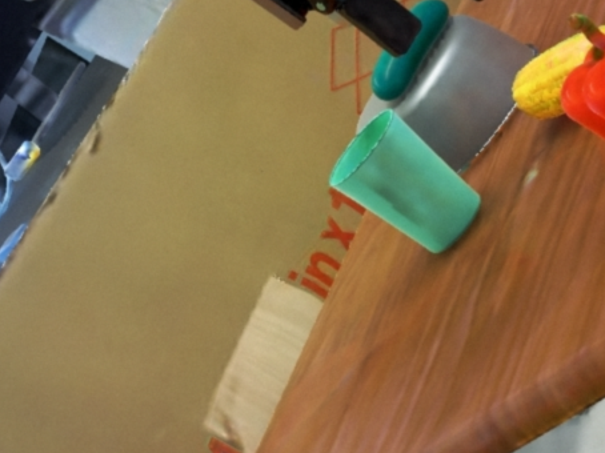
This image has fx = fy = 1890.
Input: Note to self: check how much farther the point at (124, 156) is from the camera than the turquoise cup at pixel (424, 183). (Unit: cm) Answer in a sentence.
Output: Seen from the camera, the point at (124, 156) lies further off than the turquoise cup at pixel (424, 183) by about 18.8 cm.
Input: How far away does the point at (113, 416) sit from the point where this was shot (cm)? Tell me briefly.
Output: The point at (113, 416) is at a depth of 102.4 cm.
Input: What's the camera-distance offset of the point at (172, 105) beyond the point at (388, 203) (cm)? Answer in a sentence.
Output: How much farther the point at (172, 105) is than the point at (388, 203) from the camera: 22.7 cm.
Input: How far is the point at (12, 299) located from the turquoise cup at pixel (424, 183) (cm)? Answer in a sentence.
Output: As the crow flies, the point at (12, 299) to the turquoise cup at pixel (424, 183) is 24.6 cm.
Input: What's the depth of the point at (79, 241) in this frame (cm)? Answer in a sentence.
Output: Judging by eye, the point at (79, 241) is 108.9 cm from the camera.
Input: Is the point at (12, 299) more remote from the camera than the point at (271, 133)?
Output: No.
